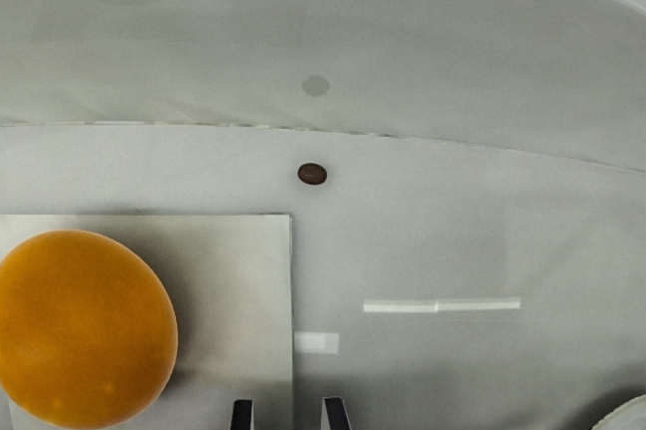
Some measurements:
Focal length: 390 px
Before grasping the loose coffee bean at (308, 170), what lateral and vertical alignment move is needed? Measure in cm.
Right by 0.7 centimetres; up by 8.3 centimetres

For a student exercise: find the displacement, in the gripper frame, from the fingertips to the spot at (401, 193). Measure in cm.
Right by 4.2 centimetres; up by 7.5 centimetres; forward by 2.9 centimetres

camera image wise should i go up or down to be aiming at the spot at (500, 124)
Up

In the gripper's own frame, what is the left/right and up/down move toward the spot at (443, 385)? Measure in cm.
Right by 6.2 centimetres; up by 0.2 centimetres

Robot, how far forward along the gripper's axis is the loose coffee bean at (308, 170) from your fingertips? Measure in cm.
2.6 centimetres

How far ahead, along the approach direction, is the spot at (500, 124) from the gripper fingers? Measure in cm.
0.5 centimetres

Is the spot at (500, 124) left or right of the robot hand?
Right

What is the depth value of the spot at (443, 385)? Measure in cm.
13.1 centimetres

